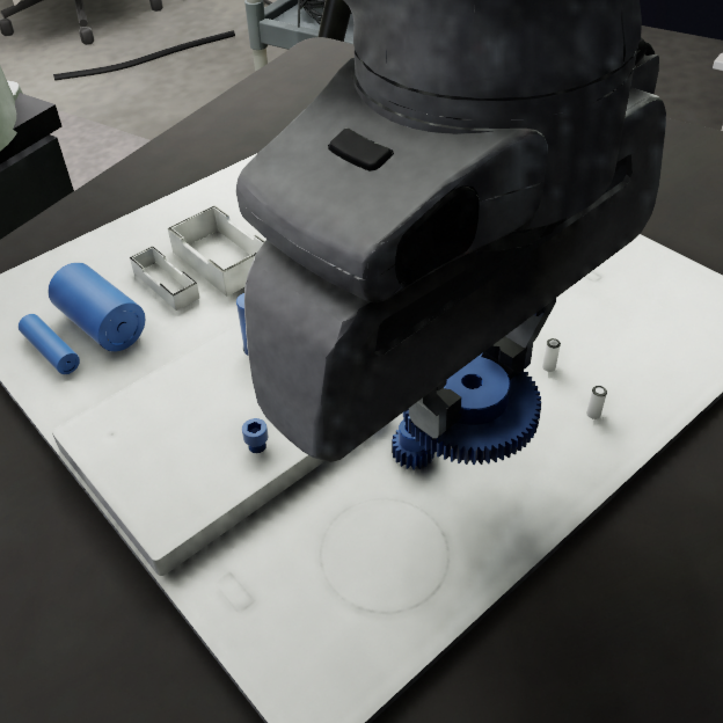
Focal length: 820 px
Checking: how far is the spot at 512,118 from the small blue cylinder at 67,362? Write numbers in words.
Three hundred thirty-one millimetres
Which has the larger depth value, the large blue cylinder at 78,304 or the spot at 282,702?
The large blue cylinder at 78,304
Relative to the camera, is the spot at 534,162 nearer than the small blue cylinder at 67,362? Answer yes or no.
Yes
